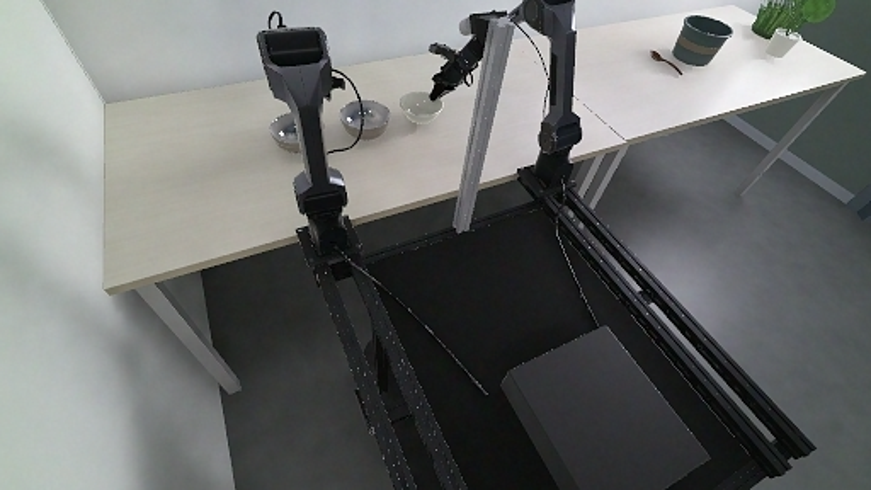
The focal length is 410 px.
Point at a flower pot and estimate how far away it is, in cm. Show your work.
Pixel: (703, 46)
Edges: (693, 66), (712, 17)
Span in pixels = √((712 − 693)² + (66 − 17)²) = 53 px
Actual span ≈ 22.6 cm
Depth = focal length × actual span ÷ span in pixels = 410 × 22.6 ÷ 53 = 174.8 cm
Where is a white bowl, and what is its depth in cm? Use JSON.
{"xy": [424, 111], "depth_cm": 128.9}
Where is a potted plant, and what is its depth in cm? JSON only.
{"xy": [781, 39], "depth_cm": 175.9}
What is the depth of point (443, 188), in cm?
110.4
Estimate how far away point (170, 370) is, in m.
1.06
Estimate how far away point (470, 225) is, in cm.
104.2
